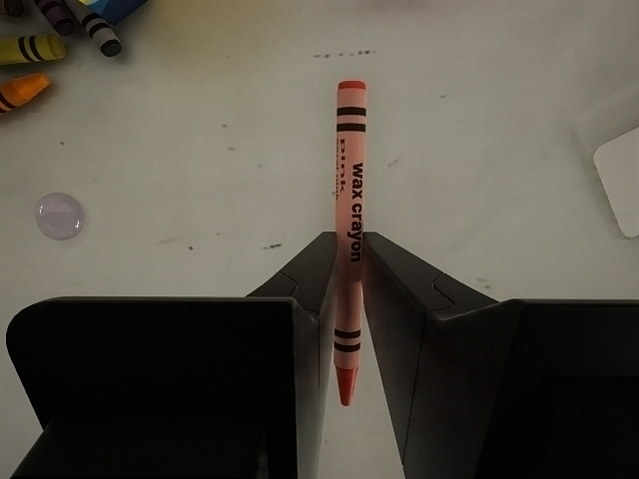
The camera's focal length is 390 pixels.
> What is the direct line distance between the yellow crayon at (35, 48) and the orange crayon at (8, 98)?
(a) 96 mm (b) 46 mm (c) 22 mm
c
> What is the direct line distance between the purple crayon at (54, 18) and the translucent gem at (56, 224)?
(a) 295 mm (b) 187 mm (c) 76 mm (d) 119 mm
c
> What is the direct line distance between the spot at pixel (523, 139) and the spot at pixel (471, 413)?
(a) 88 mm (b) 55 mm (c) 141 mm (d) 34 mm
c
> What is the direct line distance between the spot at pixel (604, 64) and the spot at pixel (595, 265)?
(a) 155 mm (b) 563 mm (c) 81 mm (d) 295 mm
c
> What is the direct line distance between the spot at pixel (520, 194) and the spot at pixel (339, 418)?
(a) 206 mm (b) 126 mm
b
> How far away does the translucent gem at (56, 224) sit from the point where this was shot?
(a) 70 mm (b) 154 mm (c) 32 mm
b
> Checking: how far is the yellow crayon at (35, 48) from my camera right now?
(a) 77 mm (b) 41 mm (c) 145 mm (d) 22 mm
c
